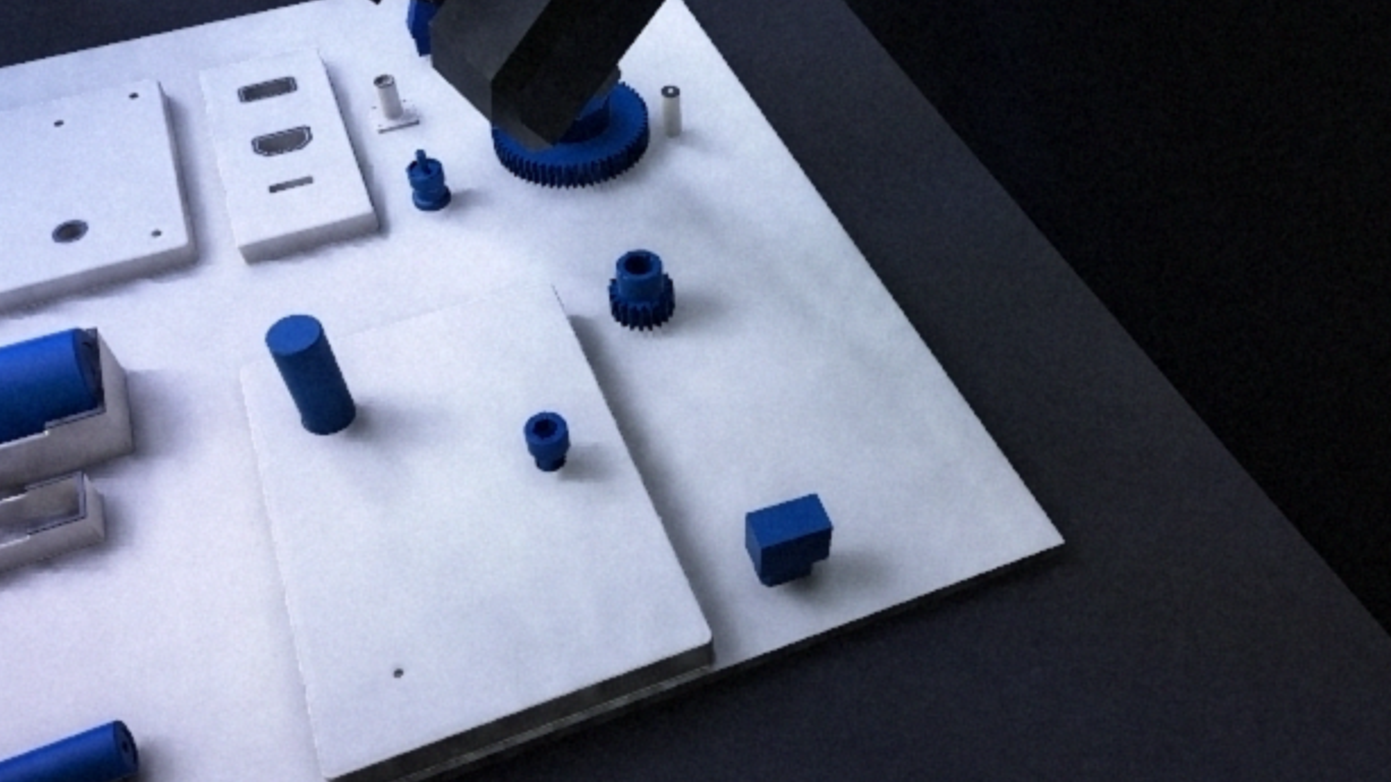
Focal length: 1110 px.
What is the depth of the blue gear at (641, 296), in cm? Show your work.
Physical size ≈ 2.7 cm
Edges: (641, 249), (641, 330)
Size in the image = 330 - 249 = 81 px
Depth = focal length * physical size / size in the image = 1110 * 2.7 / 81 = 37.0 cm
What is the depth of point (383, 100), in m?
0.444
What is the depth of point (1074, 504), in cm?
34.7
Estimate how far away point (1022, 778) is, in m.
0.295
